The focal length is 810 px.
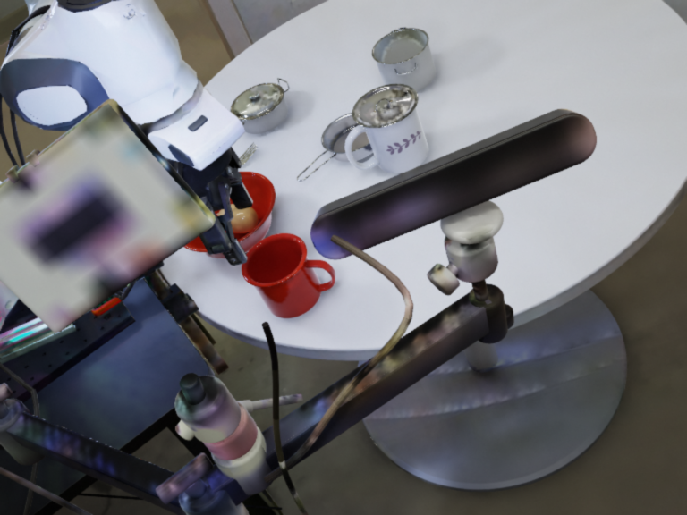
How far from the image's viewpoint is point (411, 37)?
1361mm

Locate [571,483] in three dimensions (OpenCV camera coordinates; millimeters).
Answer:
(445, 442, 1587)

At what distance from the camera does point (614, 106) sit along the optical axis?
1.173 metres

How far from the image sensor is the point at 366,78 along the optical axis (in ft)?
4.646

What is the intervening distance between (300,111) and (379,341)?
0.544 metres

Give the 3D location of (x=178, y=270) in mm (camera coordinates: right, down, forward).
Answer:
(-251, 20, 1233)

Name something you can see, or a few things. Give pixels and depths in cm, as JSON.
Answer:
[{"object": "silver pot", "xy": [413, 63], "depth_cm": 130.2}, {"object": "red mug", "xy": [272, 261], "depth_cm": 111.5}, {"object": "small silver pan", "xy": [342, 130], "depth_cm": 132.8}, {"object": "silver lid", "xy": [391, 104], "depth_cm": 117.4}]

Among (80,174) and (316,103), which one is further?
(316,103)

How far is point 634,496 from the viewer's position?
60.29 inches

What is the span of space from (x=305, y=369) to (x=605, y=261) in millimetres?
1104

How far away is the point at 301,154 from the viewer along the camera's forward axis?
4.361 feet

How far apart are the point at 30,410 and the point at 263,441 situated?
57.3cm

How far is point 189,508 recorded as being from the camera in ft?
1.643

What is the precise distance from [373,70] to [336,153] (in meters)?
0.246

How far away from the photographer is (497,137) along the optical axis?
0.480 metres

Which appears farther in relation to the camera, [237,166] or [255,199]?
[255,199]

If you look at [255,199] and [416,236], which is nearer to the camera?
[416,236]

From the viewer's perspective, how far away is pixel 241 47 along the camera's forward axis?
99.49 inches
